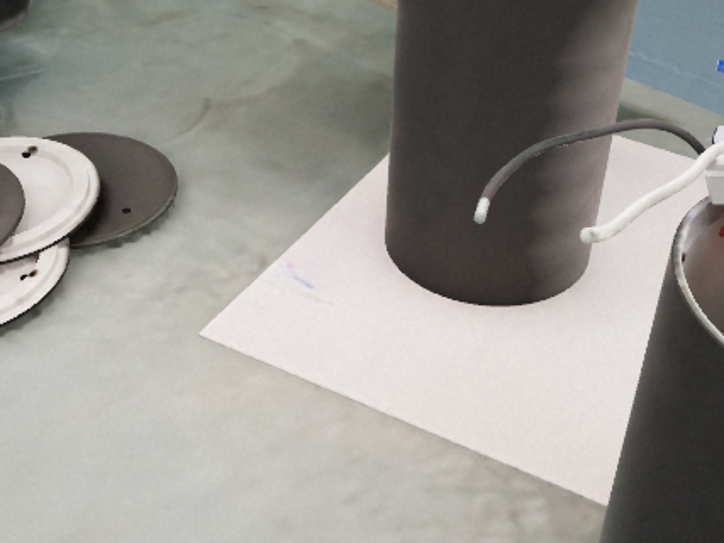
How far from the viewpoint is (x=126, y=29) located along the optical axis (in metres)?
0.688

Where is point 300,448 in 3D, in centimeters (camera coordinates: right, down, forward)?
(-2.2, 6.5, 42.9)

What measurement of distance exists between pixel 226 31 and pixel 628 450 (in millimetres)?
462

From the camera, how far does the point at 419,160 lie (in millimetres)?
469

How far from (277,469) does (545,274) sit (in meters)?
0.147

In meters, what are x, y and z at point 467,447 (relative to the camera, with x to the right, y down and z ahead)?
(0.039, 0.066, 0.429)

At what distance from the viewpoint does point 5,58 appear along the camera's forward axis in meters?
0.654

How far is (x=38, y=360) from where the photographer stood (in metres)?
0.462

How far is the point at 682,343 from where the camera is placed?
256 mm

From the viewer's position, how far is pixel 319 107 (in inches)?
24.61

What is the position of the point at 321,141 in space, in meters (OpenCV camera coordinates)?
(-0.021, -0.067, 0.598)

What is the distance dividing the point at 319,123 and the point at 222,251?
0.122m

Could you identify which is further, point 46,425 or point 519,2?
point 46,425

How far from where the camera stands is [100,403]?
1.458 feet

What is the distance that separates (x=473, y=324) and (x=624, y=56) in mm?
126

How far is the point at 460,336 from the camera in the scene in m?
0.479

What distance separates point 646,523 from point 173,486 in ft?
0.615

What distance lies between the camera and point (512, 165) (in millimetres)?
251

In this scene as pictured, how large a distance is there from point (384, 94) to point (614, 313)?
0.690ft
